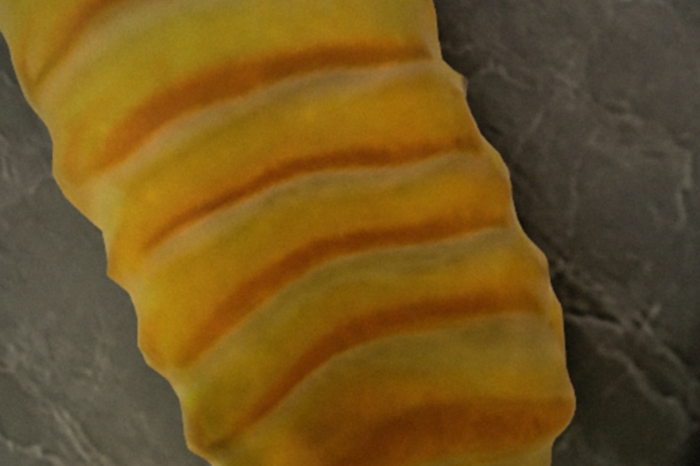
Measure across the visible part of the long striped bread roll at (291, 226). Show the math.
Real size ≈ 5.8 cm
Endpoints: (131, 298), (486, 141)
Size in pixels = sqrt((486 - 131)^2 + (298 - 141)^2) = 388 px
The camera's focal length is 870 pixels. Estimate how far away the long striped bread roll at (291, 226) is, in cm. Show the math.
Distance from the camera = focal length * real size / size in pixels = 870 * 5.8 / 388 = 13.0 cm
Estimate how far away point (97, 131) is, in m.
0.12
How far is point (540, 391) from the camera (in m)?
0.13
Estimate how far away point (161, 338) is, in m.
0.12
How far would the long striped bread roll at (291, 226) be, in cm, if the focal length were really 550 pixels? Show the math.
Distance from the camera = focal length * real size / size in pixels = 550 * 5.8 / 388 = 8.2 cm
